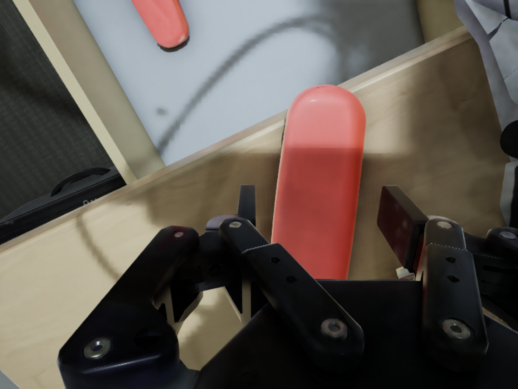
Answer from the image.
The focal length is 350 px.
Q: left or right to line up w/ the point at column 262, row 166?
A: Relative to the end effector, the point at column 262, row 166 falls on the left.
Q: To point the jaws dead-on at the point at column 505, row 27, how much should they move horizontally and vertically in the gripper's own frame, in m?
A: Pointing the fingers straight at the point at column 505, row 27 calls for a shift of 0.078 meters to the right and 0.077 meters up.
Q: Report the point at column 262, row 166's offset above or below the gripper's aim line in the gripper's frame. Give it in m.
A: In the gripper's own frame, the point at column 262, row 166's up/down displacement from the approach line is 0.009 meters up.
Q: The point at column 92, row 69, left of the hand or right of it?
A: To grasp the point at column 92, row 69, the jaws have to slide left.
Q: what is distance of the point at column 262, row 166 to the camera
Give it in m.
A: In this image, the depth of the point at column 262, row 166 is roughly 0.188 meters.
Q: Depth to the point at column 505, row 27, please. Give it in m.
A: The distance from the camera to the point at column 505, row 27 comes out to 0.149 meters.
